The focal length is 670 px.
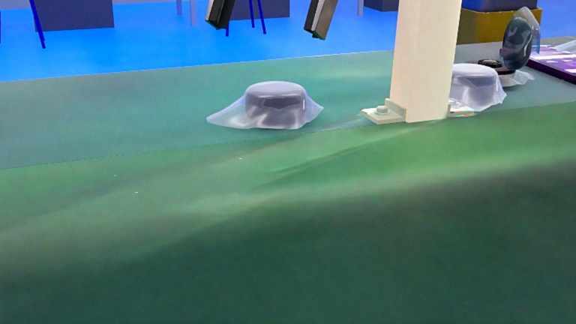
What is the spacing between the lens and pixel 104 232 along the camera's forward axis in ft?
1.358

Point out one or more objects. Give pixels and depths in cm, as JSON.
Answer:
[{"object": "round case", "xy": [261, 106], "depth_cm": 59.5}, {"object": "white post", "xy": [418, 29], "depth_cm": 58.9}]

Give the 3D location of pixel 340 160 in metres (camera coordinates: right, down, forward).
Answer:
(0.042, -0.001, 0.530)

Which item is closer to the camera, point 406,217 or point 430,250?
point 430,250

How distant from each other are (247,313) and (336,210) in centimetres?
13.0

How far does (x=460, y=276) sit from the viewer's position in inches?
14.41

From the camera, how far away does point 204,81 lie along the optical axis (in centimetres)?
76.1

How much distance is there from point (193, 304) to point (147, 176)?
0.587 ft

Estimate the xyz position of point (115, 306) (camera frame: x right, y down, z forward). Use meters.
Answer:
(-0.087, 0.073, 0.339)

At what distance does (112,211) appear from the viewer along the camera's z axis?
0.443 metres

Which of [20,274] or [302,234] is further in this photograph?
[302,234]

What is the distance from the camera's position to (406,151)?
548mm

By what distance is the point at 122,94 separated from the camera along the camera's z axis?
71.1cm

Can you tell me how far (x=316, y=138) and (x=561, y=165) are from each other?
0.647 ft

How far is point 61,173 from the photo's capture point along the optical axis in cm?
50.4

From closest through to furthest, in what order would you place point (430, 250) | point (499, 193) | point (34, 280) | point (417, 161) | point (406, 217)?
point (34, 280)
point (430, 250)
point (406, 217)
point (499, 193)
point (417, 161)

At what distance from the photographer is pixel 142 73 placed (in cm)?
79.4

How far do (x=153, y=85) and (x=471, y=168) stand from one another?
0.382 meters
